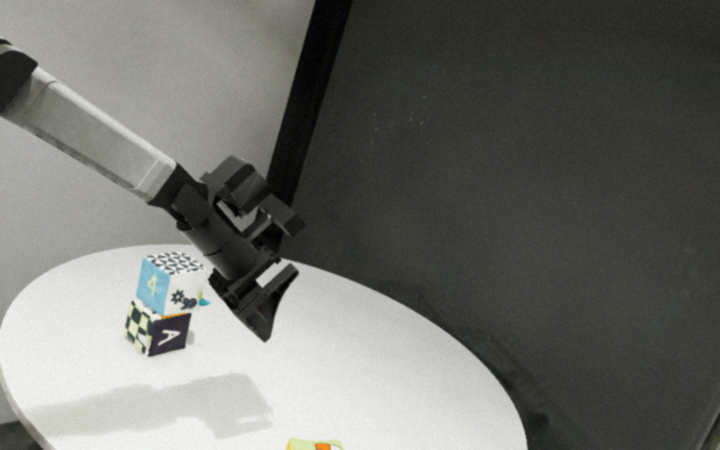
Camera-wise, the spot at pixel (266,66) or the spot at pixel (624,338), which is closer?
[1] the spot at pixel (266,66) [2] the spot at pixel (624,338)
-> 2
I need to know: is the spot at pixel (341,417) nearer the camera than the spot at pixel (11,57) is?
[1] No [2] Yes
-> 1
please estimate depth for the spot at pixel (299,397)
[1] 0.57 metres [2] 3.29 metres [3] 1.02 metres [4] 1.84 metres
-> 3
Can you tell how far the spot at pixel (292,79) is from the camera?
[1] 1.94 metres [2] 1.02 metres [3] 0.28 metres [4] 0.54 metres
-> 1
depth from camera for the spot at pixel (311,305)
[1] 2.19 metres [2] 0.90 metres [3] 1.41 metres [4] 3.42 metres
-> 3
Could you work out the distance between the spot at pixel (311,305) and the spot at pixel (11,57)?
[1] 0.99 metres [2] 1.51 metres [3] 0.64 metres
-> 1
